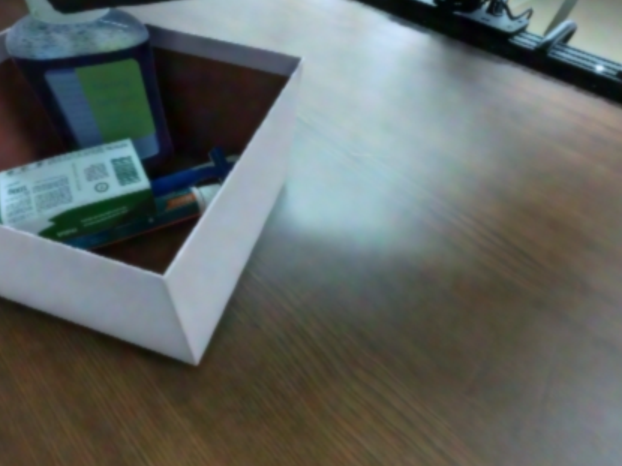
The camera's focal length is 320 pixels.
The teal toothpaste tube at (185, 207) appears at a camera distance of 0.232 m.
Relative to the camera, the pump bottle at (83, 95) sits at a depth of 0.209 m.
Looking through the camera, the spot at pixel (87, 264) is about 0.112 m away.
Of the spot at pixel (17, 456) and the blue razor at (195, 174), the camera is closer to the spot at pixel (17, 456).
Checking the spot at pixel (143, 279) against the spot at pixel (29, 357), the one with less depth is the spot at pixel (143, 279).
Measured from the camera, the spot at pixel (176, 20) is 0.500 m away.
